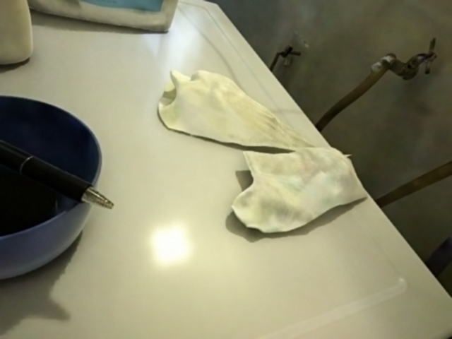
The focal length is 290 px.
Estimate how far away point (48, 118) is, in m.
0.20
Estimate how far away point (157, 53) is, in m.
0.40
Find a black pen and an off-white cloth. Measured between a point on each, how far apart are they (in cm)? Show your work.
Black pen: at (18, 166), depth ≈ 14.5 cm
Off-white cloth: at (268, 202), depth ≈ 25.3 cm
Gap in the image plane ≈ 14.3 cm
Depth gap = 25.3 - 14.5 = 10.8 cm
Straight-line distance = sqrt(gap in the image plane^2 + depth gap^2) = sqrt(14.3^2 + 10.8^2) = 17.9 cm
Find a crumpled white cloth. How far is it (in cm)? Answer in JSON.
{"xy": [234, 113], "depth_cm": 30.6}
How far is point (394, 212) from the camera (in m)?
0.60
